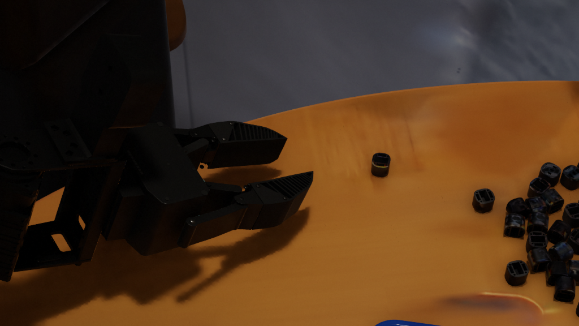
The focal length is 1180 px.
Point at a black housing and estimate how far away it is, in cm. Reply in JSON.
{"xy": [377, 167], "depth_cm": 94.3}
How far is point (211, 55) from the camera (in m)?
2.097
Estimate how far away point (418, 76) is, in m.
2.070
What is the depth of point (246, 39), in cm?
212.5
